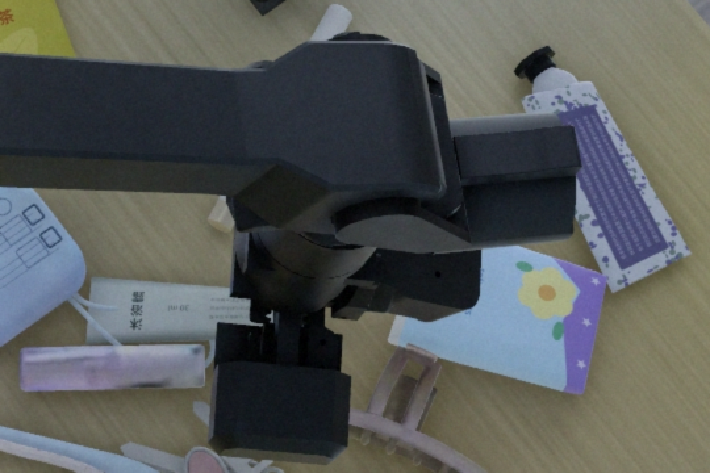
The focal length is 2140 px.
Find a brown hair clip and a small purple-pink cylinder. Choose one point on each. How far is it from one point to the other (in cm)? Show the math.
Brown hair clip: at (374, 427), depth ~ 105.9 cm
Small purple-pink cylinder: at (87, 365), depth ~ 107.2 cm
Difference across the image ~ 14.7 cm
Depth difference = 107.2 - 105.9 = 1.3 cm
Total distance = sqrt(difference across the image**2 + depth difference**2) = sqrt(14.7**2 + 1.3**2) = 14.8 cm
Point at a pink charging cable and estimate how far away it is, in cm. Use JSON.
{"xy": [57, 460], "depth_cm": 106.2}
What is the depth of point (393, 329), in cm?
108.4
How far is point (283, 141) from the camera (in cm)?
79.6
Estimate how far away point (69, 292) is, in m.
1.089
